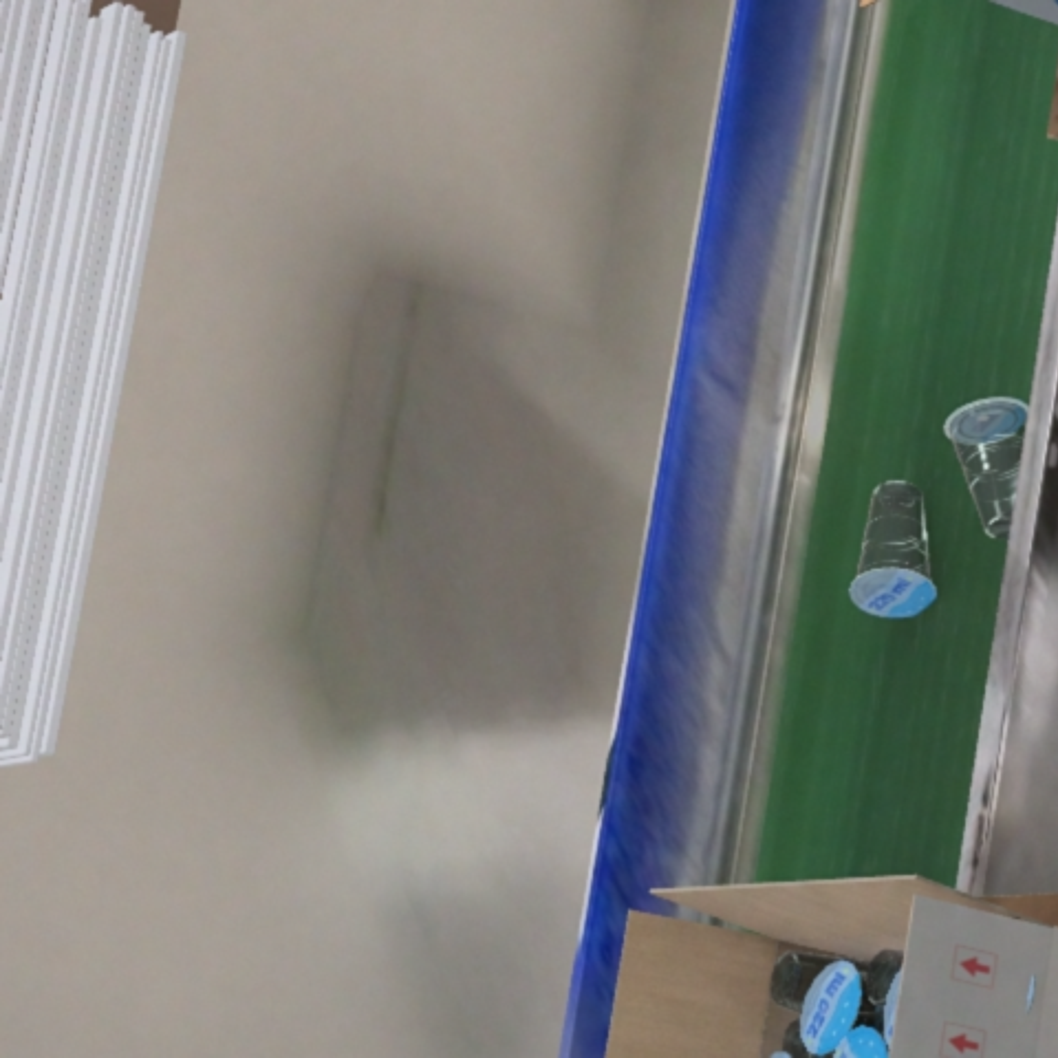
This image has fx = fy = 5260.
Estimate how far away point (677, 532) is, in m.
3.973
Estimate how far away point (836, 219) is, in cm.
403.2
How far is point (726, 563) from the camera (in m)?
3.991
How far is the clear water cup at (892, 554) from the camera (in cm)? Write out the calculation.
Actual span ≈ 10.0 cm
Endpoints: (892, 480), (892, 616)
Span in pixels = 616 - 480 = 136 px
Distance from the camera = focal length * actual span / span in pixels = 5260 * 10.0 / 136 = 386.8 cm
